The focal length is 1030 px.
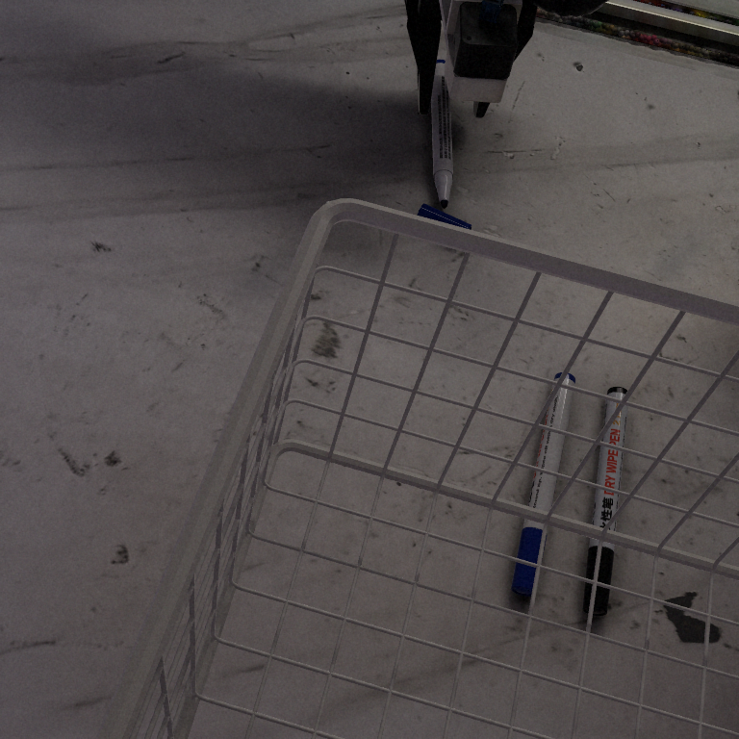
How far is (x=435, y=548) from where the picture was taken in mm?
558

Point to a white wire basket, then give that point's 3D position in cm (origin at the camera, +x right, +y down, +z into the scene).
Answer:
(152,669), at (-2.8, 3.9, 13.4)

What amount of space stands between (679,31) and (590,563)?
1.490 feet

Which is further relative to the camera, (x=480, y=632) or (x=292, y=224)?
(x=292, y=224)

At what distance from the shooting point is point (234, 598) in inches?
21.12

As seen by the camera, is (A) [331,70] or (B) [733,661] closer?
(B) [733,661]

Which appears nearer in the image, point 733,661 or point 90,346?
point 733,661

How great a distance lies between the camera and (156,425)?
58.2 cm

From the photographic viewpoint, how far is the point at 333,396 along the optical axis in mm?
599

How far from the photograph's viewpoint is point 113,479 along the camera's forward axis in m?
0.564

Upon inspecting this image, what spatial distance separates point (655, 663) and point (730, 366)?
1.289 feet

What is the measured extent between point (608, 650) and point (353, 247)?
0.286 metres

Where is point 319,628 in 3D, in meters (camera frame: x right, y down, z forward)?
(-0.026, 0.134, 0.532)

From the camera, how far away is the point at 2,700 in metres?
0.503

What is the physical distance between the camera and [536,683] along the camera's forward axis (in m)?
0.526

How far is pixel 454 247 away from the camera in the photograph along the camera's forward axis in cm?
17.6

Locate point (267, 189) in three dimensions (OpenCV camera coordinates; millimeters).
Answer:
(-67, -117, 672)

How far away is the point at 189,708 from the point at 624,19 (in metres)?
0.731
